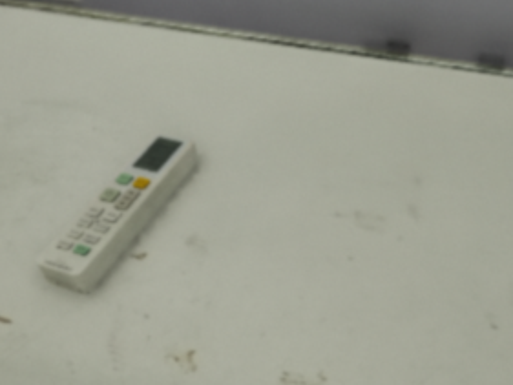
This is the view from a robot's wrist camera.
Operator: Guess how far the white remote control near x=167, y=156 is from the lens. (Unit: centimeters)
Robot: 48.2 centimeters from the camera.
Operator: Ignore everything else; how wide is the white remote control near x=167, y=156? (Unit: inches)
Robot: roughly 1.5 inches
